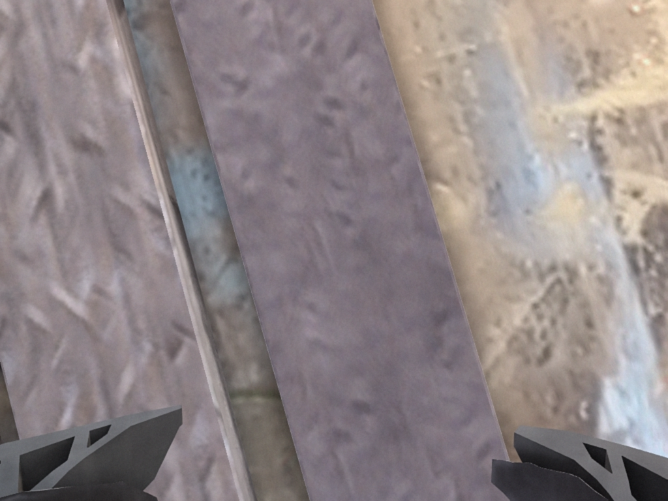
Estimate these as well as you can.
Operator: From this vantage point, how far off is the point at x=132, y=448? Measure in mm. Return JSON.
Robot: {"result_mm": 104}
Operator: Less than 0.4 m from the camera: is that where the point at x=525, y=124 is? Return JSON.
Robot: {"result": true}
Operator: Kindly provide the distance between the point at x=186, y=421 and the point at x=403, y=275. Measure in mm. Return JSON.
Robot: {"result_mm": 90}
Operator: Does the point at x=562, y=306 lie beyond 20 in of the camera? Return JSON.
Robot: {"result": false}
